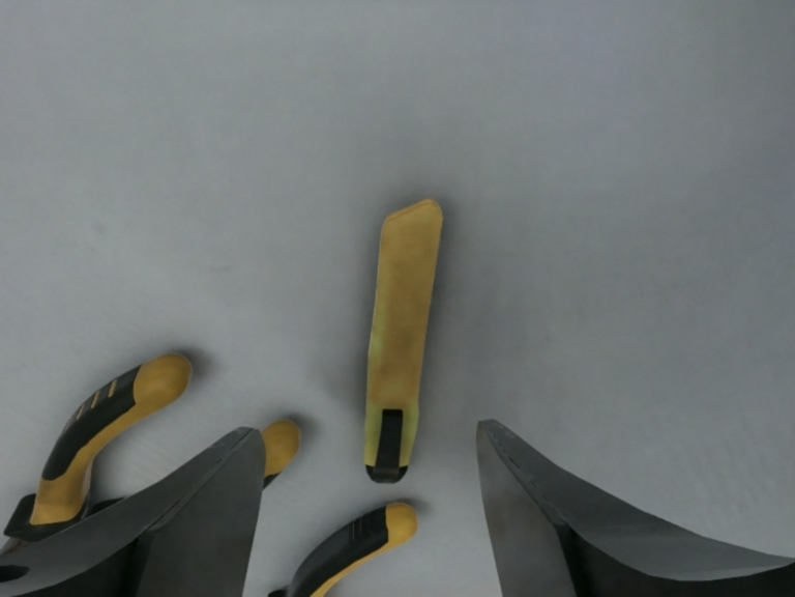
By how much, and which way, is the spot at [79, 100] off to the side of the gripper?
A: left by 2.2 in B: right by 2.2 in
A
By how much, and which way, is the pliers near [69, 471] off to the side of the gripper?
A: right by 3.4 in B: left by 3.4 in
B
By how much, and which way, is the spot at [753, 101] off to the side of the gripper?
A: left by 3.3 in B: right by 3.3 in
B
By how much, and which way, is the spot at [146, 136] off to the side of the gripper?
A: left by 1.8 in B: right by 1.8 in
A
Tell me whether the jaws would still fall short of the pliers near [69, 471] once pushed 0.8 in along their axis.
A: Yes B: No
B
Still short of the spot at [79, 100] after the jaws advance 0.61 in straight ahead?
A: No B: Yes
B
